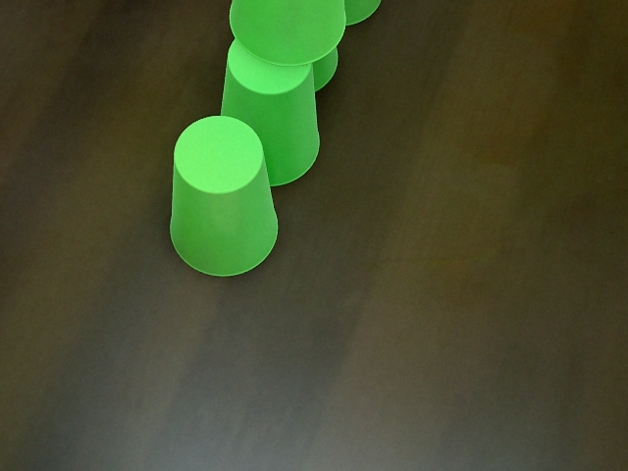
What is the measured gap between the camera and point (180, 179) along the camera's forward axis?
452 mm

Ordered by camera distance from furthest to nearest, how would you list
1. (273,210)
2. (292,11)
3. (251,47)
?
1. (273,210)
2. (251,47)
3. (292,11)

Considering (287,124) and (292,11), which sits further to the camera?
(287,124)

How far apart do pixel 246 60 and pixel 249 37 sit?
0.013 m

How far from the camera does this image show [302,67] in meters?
0.477

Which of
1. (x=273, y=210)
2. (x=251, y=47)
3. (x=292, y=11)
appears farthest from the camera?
(x=273, y=210)

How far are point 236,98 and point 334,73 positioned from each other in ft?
0.355

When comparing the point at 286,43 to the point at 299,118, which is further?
the point at 299,118

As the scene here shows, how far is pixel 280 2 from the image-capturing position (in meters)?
0.438

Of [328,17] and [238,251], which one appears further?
[238,251]

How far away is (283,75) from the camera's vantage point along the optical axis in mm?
475

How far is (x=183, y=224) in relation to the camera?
0.486 meters

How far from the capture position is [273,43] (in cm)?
46.3

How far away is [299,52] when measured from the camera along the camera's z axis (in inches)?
18.45

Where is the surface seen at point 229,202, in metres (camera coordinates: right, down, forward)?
(-0.040, -0.016, 0.454)

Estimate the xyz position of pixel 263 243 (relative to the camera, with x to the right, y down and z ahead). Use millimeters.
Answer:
(-27, 4, 510)

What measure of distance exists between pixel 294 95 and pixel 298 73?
0.037ft

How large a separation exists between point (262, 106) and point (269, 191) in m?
0.043

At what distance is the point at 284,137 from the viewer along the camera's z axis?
0.504 m

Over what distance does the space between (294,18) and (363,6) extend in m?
0.146

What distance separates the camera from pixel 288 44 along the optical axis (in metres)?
0.463

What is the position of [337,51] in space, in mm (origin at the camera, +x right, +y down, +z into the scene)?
(14, -112, 581)
